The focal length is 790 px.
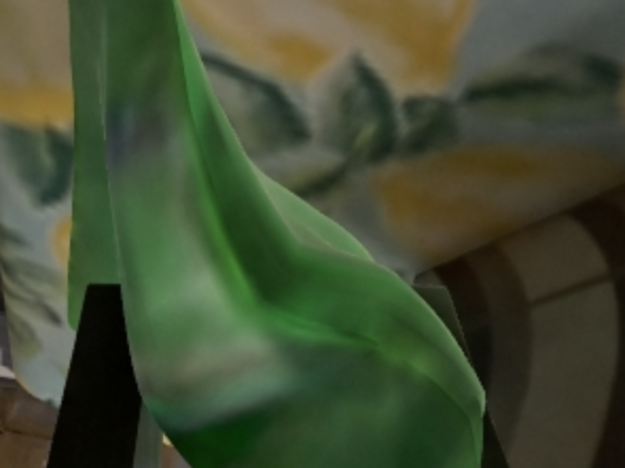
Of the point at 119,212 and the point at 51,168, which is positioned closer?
the point at 119,212

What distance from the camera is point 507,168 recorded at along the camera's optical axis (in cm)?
21.4

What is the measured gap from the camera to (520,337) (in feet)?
0.674

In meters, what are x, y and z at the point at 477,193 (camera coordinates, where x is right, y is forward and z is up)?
(0.045, 0.224, 0.011)

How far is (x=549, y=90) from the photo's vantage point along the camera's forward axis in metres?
0.192

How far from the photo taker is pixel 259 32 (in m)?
0.194

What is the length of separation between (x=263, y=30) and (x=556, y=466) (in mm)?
120

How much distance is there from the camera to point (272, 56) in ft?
0.653

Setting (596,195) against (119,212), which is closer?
(119,212)

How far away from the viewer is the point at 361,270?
7.0 centimetres

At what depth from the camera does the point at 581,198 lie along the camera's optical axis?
0.715 ft

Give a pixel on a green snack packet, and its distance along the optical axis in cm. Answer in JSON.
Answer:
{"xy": [259, 322], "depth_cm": 6.0}

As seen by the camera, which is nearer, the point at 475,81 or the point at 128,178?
the point at 128,178

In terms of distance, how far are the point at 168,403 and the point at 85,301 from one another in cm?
2.0

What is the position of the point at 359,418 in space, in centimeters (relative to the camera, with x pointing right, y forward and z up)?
(0.4, 6.5, -1.5)

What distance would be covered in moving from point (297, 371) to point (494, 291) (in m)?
0.168

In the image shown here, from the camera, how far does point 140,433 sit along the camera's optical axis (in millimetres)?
64

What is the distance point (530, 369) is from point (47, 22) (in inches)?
5.90
